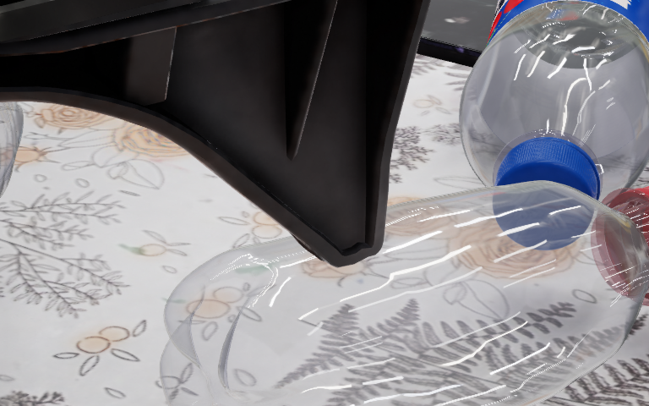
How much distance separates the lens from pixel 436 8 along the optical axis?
2.562 feet

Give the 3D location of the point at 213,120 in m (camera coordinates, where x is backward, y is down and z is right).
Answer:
(-0.389, -0.016, -0.022)

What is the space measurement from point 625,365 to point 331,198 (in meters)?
0.15

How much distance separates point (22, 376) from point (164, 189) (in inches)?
4.80

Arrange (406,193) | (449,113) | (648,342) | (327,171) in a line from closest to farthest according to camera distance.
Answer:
(327,171) < (648,342) < (406,193) < (449,113)

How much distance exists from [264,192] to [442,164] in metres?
0.26

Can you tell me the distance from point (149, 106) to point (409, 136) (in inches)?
12.53

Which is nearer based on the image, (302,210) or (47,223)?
(302,210)

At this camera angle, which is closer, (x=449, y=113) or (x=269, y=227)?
(x=269, y=227)

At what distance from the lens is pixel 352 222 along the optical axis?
42.1cm

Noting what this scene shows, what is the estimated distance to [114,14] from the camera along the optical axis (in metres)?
0.34

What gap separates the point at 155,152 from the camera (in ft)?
2.21

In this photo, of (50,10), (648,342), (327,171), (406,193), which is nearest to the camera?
(50,10)

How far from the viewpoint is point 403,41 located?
0.39 metres

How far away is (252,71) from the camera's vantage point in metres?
0.39

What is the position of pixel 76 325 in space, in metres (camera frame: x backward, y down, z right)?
(-0.568, 0.036, -0.072)

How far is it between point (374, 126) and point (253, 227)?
0.21m

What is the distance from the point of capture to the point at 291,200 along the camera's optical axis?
1.343ft

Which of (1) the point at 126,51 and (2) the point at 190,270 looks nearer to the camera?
(1) the point at 126,51

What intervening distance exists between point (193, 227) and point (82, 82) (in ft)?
0.87

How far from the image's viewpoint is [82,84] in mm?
357

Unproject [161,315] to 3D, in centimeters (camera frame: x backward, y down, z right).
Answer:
(-57.1, 3.3, -4.8)

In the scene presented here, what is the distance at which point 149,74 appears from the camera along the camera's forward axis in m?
0.36
